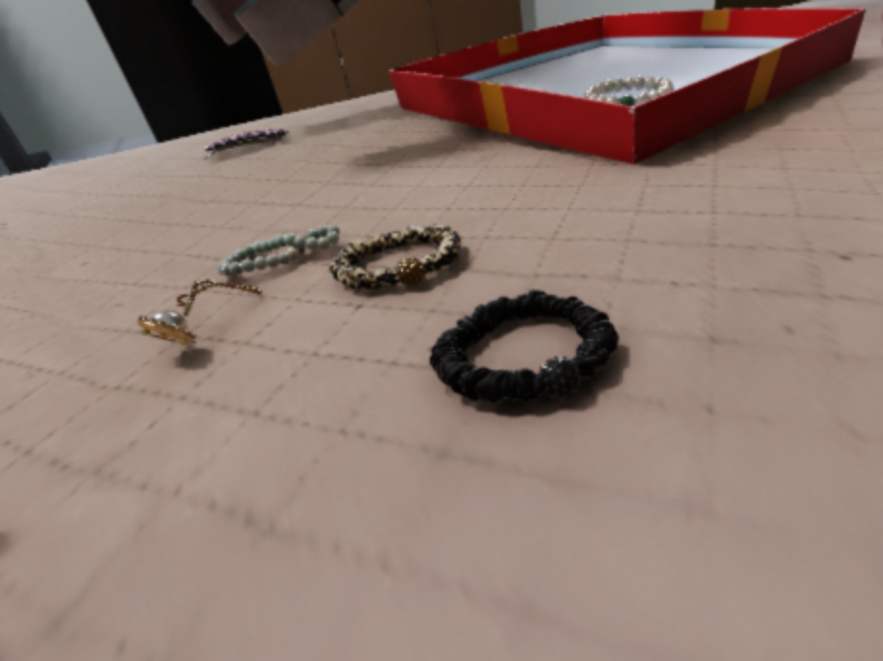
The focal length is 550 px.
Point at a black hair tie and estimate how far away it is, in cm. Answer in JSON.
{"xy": [492, 386], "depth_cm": 15.5}
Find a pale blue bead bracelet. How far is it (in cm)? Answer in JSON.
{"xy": [247, 264], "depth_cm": 25.9}
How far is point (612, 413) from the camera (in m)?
0.154
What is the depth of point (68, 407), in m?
0.194
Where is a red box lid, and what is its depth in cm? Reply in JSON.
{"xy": [513, 74], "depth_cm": 52.4}
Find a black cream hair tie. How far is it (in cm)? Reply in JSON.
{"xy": [438, 234], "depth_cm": 25.5}
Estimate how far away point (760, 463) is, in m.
0.135
